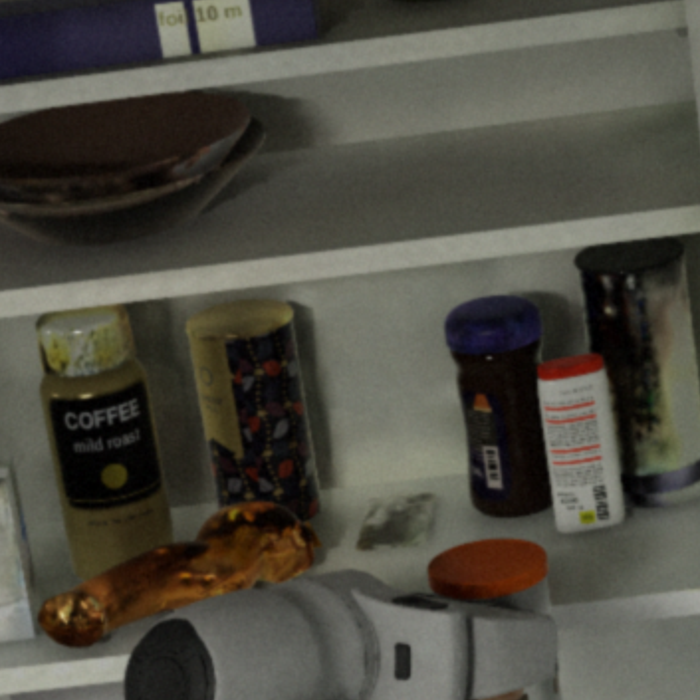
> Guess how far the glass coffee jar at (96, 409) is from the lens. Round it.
2.5 metres
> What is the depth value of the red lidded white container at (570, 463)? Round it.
2.5 metres
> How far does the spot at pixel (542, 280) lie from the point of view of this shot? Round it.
2.6 metres
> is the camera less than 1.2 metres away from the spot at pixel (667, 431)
no
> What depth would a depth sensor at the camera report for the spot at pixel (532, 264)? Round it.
2.6 metres
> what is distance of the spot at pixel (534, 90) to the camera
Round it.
2.5 metres
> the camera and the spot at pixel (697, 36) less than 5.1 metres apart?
yes
